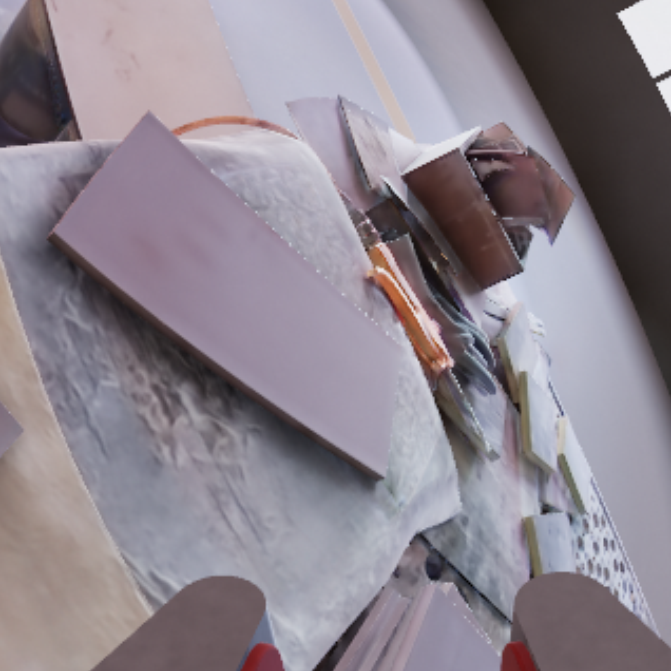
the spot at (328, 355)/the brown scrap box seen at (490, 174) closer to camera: The spot at (328, 355)
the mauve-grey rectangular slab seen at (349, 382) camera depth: 42 cm
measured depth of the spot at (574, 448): 83 cm
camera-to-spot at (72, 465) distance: 25 cm
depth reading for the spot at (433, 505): 49 cm
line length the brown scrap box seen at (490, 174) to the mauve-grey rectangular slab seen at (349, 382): 39 cm
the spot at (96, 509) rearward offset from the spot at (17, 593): 4 cm
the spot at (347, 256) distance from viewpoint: 49 cm
